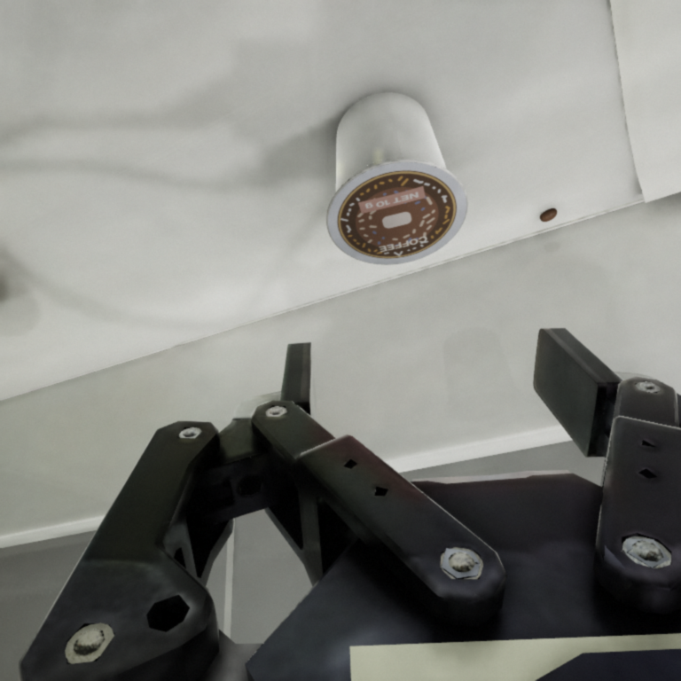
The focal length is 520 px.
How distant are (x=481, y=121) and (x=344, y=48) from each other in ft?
0.21

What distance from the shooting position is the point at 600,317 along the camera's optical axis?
231mm

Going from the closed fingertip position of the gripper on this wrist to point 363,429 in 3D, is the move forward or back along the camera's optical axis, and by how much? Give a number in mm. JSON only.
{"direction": "forward", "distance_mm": 80}

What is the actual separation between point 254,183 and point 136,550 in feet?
0.58

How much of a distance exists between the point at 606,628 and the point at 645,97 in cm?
20.5

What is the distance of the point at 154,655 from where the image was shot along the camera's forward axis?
0.07 meters

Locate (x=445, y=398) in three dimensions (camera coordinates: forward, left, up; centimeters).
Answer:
(24.2, -4.9, -2.7)

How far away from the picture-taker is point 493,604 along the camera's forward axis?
0.07m

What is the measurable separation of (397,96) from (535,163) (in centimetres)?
7.4

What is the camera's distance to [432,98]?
19.8 centimetres

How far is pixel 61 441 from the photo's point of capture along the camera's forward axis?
1.087ft

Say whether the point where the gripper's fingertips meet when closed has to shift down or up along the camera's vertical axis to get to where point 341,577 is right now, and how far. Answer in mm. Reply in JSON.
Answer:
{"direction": "down", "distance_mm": 32}

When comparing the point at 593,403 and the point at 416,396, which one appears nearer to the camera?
the point at 593,403

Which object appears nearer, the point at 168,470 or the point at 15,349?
the point at 168,470

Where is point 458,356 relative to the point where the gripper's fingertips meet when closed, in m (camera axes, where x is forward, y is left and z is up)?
(0.078, -0.030, -0.003)

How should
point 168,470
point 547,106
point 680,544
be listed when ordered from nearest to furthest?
point 680,544 → point 168,470 → point 547,106

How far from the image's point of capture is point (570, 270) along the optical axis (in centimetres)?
24.7

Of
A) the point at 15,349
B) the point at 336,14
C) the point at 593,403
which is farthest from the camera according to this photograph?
the point at 15,349

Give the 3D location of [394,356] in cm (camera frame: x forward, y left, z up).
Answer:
(26.4, -2.7, -0.8)

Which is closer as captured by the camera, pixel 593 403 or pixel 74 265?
pixel 593 403

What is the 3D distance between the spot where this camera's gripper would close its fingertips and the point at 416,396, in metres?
0.08

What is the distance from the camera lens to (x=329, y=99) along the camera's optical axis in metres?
0.20

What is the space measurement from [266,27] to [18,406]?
317mm

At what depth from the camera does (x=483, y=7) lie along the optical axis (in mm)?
171

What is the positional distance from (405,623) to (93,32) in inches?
7.59

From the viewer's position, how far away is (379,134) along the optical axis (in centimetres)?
17.8

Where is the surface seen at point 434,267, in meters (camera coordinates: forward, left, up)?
(0.280, -0.051, 0.039)
